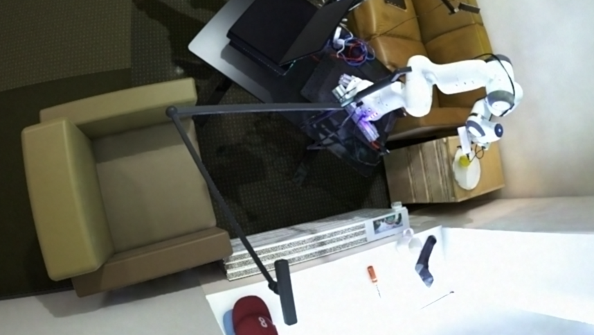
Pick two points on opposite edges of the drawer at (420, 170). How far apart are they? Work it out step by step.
Physical size ≈ 38.4 cm
Endpoints: (416, 144), (425, 202)
Apparent size = √((425 - 416)² + (202 - 144)²) = 59 px
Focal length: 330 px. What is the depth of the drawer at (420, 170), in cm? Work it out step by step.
Distance = focal length × physical size / apparent size = 330 × 38.4 / 59 = 214.8 cm
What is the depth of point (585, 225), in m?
1.095
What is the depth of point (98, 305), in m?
1.138
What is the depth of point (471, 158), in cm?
195.1
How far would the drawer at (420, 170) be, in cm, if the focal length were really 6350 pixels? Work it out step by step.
Distance = focal length × physical size / apparent size = 6350 × 38.4 / 59 = 4132.9 cm
